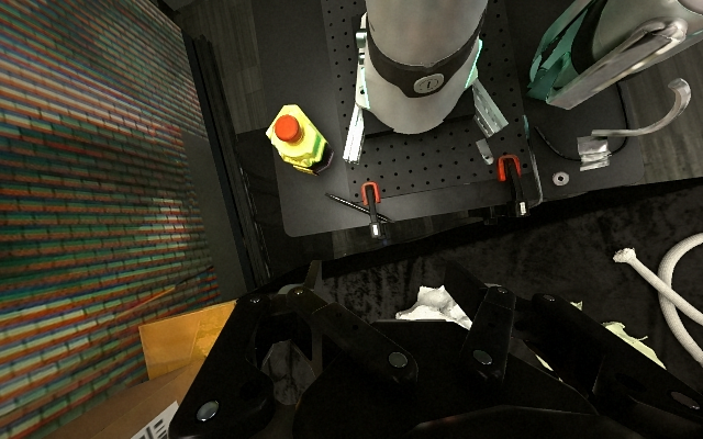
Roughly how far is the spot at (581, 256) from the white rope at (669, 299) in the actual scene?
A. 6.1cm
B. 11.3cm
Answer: B
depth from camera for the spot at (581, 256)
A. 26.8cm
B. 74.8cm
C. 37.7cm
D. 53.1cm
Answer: C
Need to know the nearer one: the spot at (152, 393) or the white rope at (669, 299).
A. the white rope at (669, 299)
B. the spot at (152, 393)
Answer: A
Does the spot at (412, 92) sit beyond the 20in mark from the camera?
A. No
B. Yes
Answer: A
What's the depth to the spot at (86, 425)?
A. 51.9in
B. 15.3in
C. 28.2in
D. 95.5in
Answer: B
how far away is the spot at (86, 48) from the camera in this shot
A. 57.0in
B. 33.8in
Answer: B
